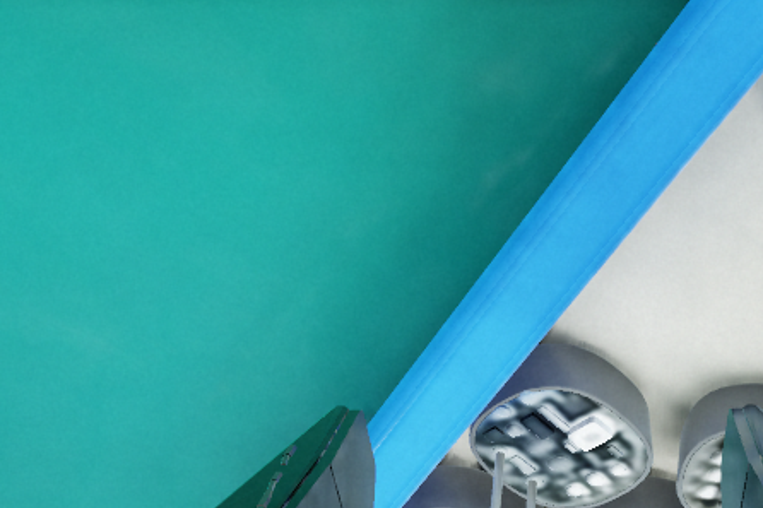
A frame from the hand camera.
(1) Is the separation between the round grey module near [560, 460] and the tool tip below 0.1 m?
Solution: yes
